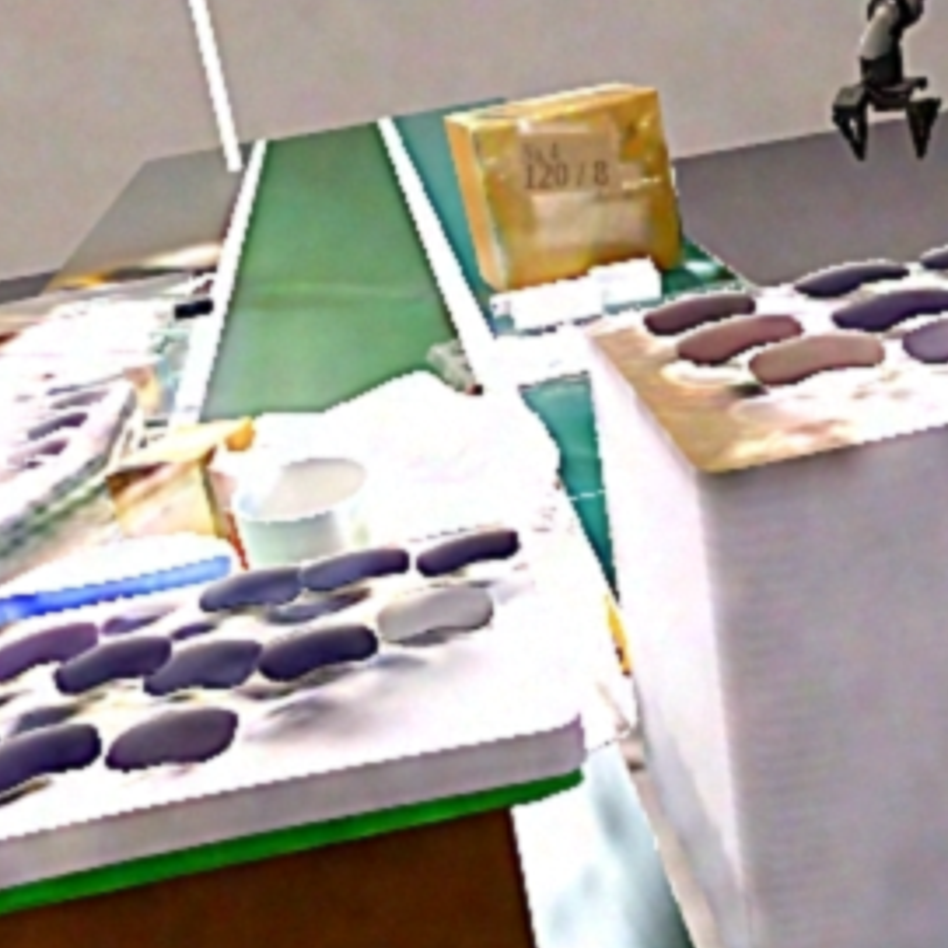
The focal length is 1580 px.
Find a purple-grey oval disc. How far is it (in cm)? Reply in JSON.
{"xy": [932, 348], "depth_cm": 82.2}
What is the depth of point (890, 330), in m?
0.899
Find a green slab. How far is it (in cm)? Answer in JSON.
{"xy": [208, 858], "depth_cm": 81.5}
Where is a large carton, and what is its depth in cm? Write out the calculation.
Position in the image: (547, 201)
Endpoints: (465, 207), (671, 171)
Size in the image = sqrt((671 - 465)^2 + (207 - 171)^2) = 209 px
True size ≈ 35.7 cm
Depth = focal length * true size / size in the image = 1580 * 35.7 / 209 = 269.9 cm
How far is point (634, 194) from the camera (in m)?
2.583
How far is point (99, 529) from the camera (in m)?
1.676
